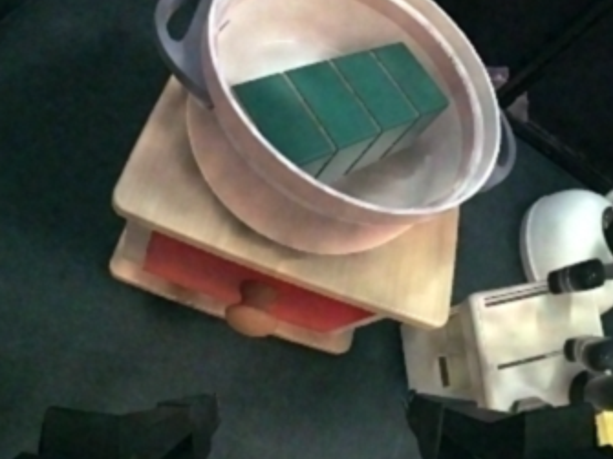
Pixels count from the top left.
1. How far does the camera sit from the pot at (235, 26)? Reply in plain English.
Roughly 19cm.
2. Is the green rectangular block at (383, 116) at less than 40cm from the camera?
yes
3. In this picture, how far from the camera is the white kettle at (588, 216)? Reply in plain English.
The camera is 35cm from the white kettle at (588, 216).
4. i need the depth for the spot at pixel (451, 249)
Reply in plain English.
I'd say 22cm.
5. The spot at pixel (467, 278) closer than 20cm to the lens?
no
6. what depth is the spot at pixel (355, 295) at
Reply in plain English.
Somewhere near 19cm.
7. Compare the depth of the spot at pixel (372, 397) and the spot at pixel (553, 458). Which is farther? Reply in plain English.
The spot at pixel (372, 397) is more distant.
8. Depth of the spot at pixel (458, 295) from the viewer? Reply in plain English.
Roughly 35cm.
